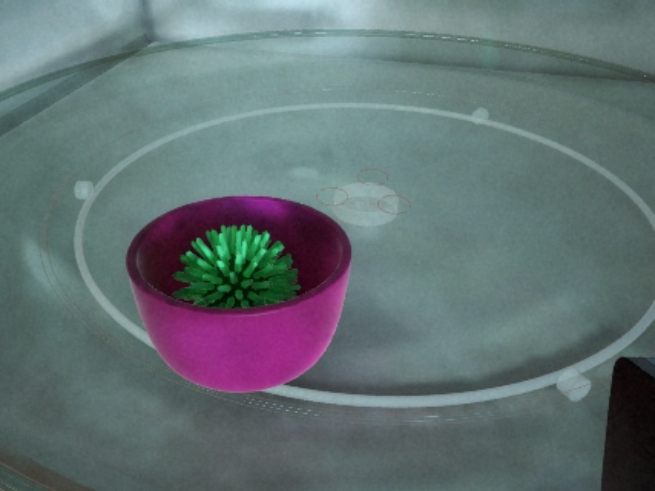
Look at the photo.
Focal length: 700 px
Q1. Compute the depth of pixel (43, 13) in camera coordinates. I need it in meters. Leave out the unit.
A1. 0.404

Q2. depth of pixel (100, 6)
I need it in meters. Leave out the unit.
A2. 0.449

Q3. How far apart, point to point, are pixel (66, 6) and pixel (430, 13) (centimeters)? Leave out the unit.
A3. 22.8

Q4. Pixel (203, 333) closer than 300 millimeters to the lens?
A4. Yes.

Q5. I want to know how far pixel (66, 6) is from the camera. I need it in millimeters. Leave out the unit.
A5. 423

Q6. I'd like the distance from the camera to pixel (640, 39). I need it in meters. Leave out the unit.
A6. 0.435

